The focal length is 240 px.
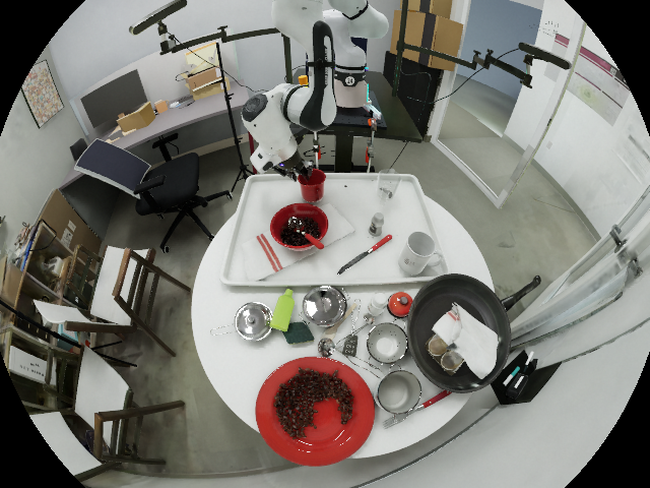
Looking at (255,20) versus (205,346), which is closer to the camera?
(205,346)

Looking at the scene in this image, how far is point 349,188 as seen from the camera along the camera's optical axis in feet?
2.71

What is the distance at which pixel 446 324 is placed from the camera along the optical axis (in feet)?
1.52

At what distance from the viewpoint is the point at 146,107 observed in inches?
49.87

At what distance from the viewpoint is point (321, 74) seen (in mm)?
396

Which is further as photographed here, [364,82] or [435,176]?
[435,176]

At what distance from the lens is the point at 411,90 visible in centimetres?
188.6

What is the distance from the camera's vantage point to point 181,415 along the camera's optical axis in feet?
2.95

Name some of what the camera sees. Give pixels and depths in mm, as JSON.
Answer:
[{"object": "red plate", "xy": [339, 442], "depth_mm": 378}, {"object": "white cloth", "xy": [477, 347], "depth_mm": 401}, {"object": "guest chair", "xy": [93, 373], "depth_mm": 627}, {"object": "clear plastic cup", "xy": [389, 185], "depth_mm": 720}, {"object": "office chair", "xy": [174, 189], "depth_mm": 1237}]

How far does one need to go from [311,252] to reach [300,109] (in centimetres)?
37.9

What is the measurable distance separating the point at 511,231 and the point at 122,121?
3467 millimetres

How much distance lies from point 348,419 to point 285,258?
0.44m

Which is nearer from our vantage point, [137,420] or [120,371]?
[137,420]

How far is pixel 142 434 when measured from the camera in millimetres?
769

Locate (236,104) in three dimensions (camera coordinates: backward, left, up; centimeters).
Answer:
(-135.3, 61.5, 96.6)

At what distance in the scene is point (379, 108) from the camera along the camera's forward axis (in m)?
0.88

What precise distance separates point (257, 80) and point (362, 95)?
1735mm

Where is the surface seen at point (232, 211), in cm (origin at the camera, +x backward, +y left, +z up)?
(-175.8, 73.6, 25.3)
